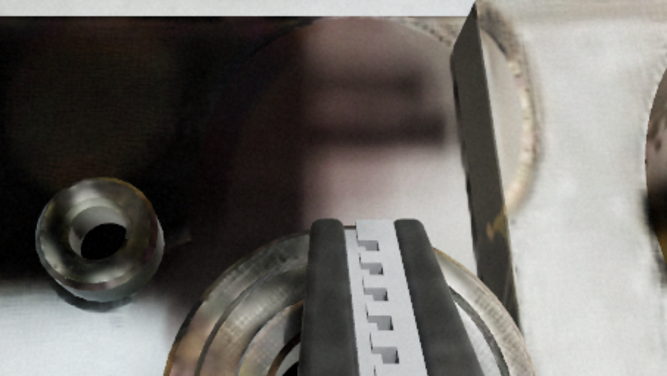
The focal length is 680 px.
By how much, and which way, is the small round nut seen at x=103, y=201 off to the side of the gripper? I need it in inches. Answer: Best guess: 1.5 in left.
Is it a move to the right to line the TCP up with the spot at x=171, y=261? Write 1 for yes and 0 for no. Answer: 0
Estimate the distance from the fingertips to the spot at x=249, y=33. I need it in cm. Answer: Looks like 7.0 cm.
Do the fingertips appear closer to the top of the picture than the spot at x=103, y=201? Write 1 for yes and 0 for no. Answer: 0.
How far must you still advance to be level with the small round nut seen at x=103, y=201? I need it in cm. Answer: I'd say 3.1 cm.
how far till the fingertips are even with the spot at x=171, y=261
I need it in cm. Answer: Roughly 3.1 cm.
